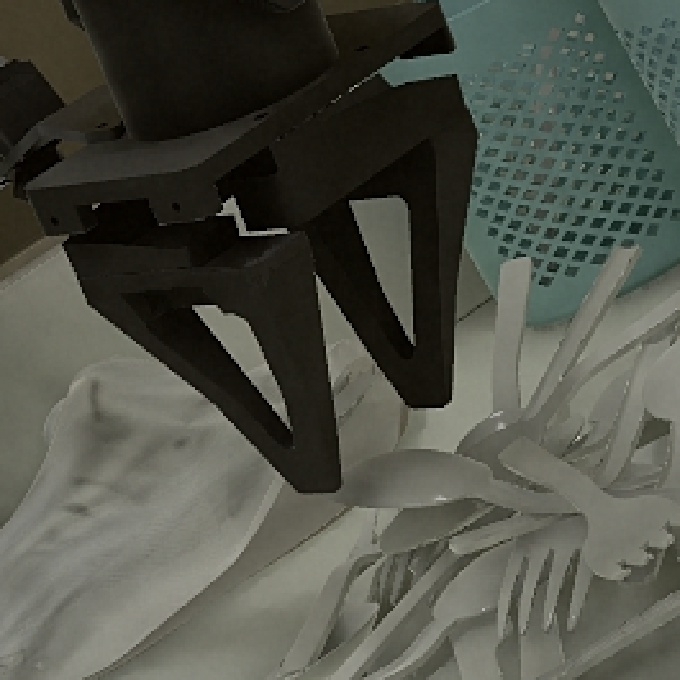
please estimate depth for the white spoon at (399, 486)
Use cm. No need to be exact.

103

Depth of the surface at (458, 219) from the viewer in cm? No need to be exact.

104

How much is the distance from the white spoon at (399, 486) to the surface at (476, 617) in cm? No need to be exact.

4

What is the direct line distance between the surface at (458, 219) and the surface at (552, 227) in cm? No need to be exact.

26

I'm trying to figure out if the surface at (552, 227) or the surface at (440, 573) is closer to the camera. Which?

surface at (440, 573)

